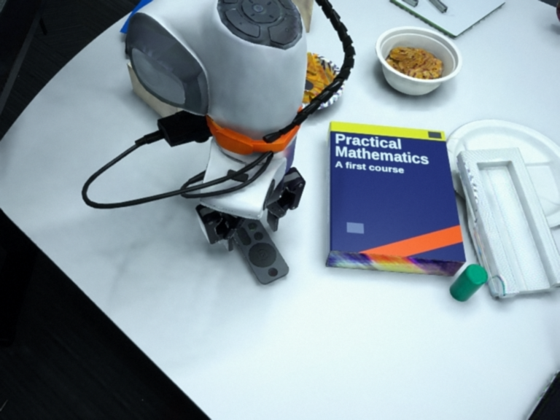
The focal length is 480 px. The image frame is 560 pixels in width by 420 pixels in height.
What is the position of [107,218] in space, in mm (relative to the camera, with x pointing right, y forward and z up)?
(-248, 685, -12)

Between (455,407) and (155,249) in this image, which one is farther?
(155,249)

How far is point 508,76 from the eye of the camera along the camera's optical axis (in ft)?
3.012

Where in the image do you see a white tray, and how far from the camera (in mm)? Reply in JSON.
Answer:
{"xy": [520, 262], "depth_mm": 659}

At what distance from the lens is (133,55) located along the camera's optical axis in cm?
44.1

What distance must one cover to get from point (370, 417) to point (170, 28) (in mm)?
470

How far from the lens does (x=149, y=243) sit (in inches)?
26.25

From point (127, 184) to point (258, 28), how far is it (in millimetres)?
426

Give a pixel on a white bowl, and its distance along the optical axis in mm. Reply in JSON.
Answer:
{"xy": [399, 33], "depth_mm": 888}

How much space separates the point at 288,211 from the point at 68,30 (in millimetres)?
1849

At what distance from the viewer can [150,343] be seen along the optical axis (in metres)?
0.589

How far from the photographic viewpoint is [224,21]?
0.367m

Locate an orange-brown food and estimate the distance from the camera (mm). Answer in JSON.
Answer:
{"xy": [436, 74], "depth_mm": 863}

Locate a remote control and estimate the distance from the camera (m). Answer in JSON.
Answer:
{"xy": [255, 235], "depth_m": 0.673}

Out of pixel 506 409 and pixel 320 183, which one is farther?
pixel 320 183

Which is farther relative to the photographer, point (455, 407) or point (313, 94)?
point (313, 94)

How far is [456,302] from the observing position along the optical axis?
64.6cm

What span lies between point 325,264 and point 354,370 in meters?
0.148

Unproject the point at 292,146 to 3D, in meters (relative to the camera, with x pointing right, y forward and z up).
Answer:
(0.013, 0.482, 0.064)

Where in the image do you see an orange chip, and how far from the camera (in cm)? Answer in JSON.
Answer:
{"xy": [321, 74], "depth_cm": 84.4}

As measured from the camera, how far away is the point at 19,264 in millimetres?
1361

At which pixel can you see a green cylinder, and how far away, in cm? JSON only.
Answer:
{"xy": [461, 284], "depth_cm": 61.9}

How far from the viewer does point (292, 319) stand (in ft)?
2.026
